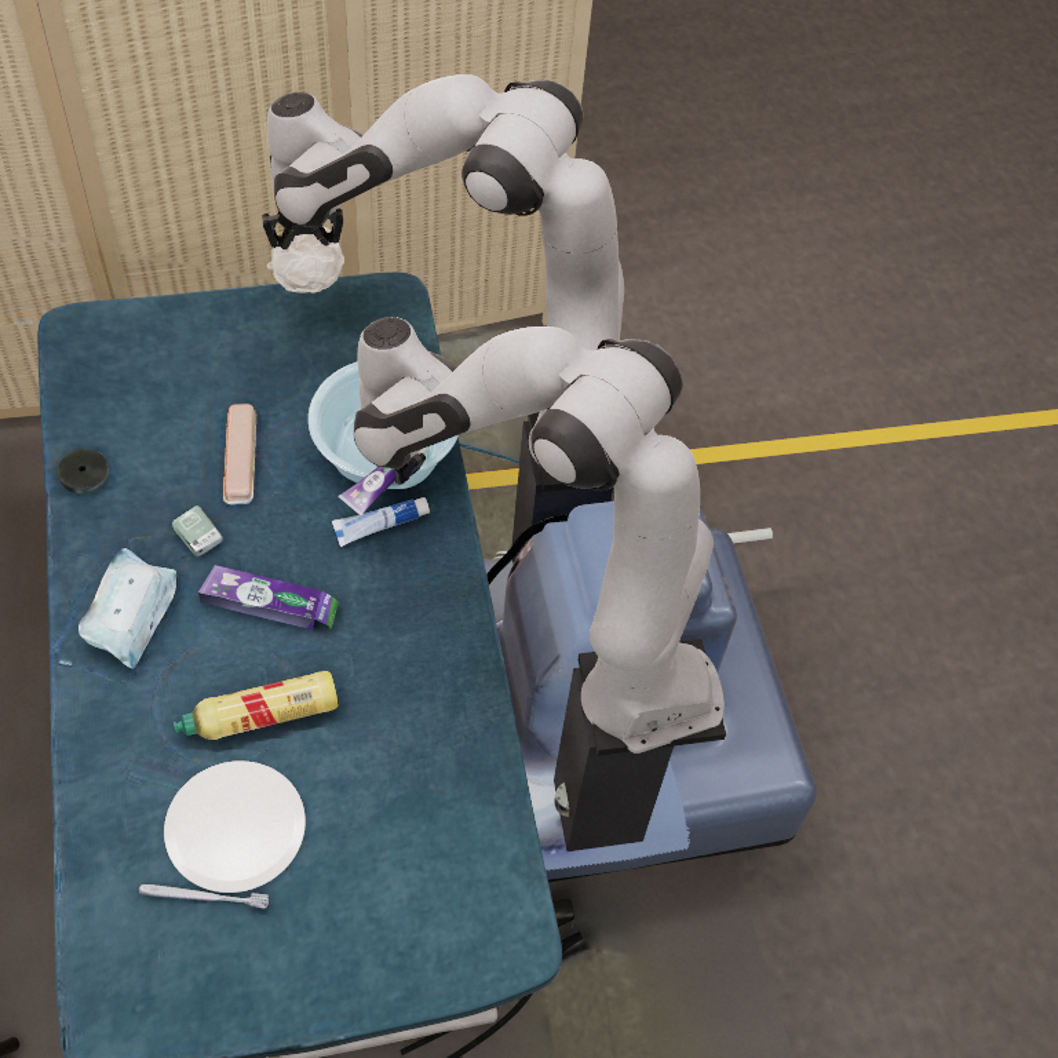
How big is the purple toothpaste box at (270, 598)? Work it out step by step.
Actual size ≈ 21.7 cm
Opposite edges: (204, 582), (334, 614)
Apparent size = √((334 - 204)² + (614 - 582)²) = 134 px
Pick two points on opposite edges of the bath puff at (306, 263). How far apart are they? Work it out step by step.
Actual size ≈ 12.2 cm
Opposite edges: (271, 254), (339, 273)
Apparent size = √((339 - 271)² + (273 - 254)²) = 71 px
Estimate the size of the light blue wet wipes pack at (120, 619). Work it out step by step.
Actual size ≈ 15.2 cm
Opposite edges: (105, 650), (149, 565)
Apparent size = √((149 - 105)² + (650 - 565)²) = 96 px
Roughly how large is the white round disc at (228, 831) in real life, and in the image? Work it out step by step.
Actual size ≈ 20.3 cm
Opposite edges: (184, 876), (284, 777)
Apparent size = √((284 - 184)² + (876 - 777)²) = 141 px
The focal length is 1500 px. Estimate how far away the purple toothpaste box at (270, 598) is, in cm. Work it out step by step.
Depth = focal length × actual size / apparent size = 1500 × 21.7 / 134 = 242.9 cm
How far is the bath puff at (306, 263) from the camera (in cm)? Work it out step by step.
Depth = focal length × actual size / apparent size = 1500 × 12.2 / 71 = 257.7 cm
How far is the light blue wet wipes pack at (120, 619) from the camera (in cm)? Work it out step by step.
Depth = focal length × actual size / apparent size = 1500 × 15.2 / 96 = 237.5 cm
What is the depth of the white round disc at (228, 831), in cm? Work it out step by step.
Depth = focal length × actual size / apparent size = 1500 × 20.3 / 141 = 216.0 cm
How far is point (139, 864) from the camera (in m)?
2.175
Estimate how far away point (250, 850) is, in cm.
219.2
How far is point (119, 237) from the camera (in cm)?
306.3
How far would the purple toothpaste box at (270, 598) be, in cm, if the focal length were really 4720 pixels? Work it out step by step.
Depth = focal length × actual size / apparent size = 4720 × 21.7 / 134 = 764.4 cm
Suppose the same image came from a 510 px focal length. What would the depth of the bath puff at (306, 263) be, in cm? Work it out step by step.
Depth = focal length × actual size / apparent size = 510 × 12.2 / 71 = 87.6 cm
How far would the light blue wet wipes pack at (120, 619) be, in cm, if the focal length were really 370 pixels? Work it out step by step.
Depth = focal length × actual size / apparent size = 370 × 15.2 / 96 = 58.6 cm
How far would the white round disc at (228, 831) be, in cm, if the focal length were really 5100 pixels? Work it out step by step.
Depth = focal length × actual size / apparent size = 5100 × 20.3 / 141 = 734.3 cm
